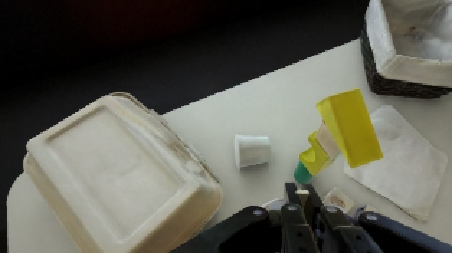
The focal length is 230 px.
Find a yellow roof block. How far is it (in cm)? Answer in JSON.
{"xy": [349, 131], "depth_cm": 17.6}
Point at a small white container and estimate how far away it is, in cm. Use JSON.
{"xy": [256, 153], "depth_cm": 30.4}
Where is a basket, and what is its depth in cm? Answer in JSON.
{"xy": [396, 30], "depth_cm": 45.4}
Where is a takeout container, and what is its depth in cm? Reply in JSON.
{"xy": [134, 171], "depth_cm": 25.0}
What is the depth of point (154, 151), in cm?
26.0
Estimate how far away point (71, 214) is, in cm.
23.2
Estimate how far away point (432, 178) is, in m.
0.33
